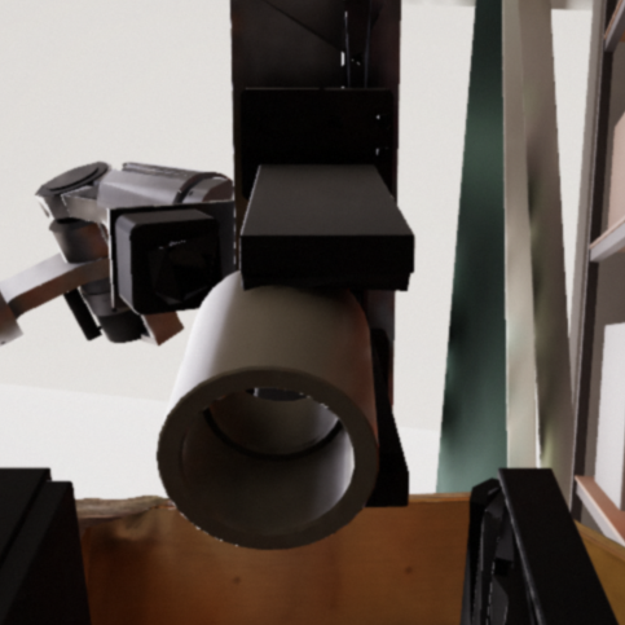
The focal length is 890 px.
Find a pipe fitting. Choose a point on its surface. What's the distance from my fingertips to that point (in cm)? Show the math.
Where the fingertips would meet: at (276, 567), depth ≈ 11.2 cm
Pipe fitting: at (286, 482), depth ≈ 14.4 cm
Forward = object depth - fingertip depth = 14.4 - 11.2 = 3.2 cm
Right of the fingertips ≈ -0.1 cm
Down from the fingertips ≈ -0.3 cm
Total distance = √(forward² + right² + down²) = √(3.2² + (-0.1)² + (-0.3)²) = 3.2 cm
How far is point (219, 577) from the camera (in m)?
0.661
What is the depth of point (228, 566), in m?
0.663
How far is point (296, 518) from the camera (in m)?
0.135
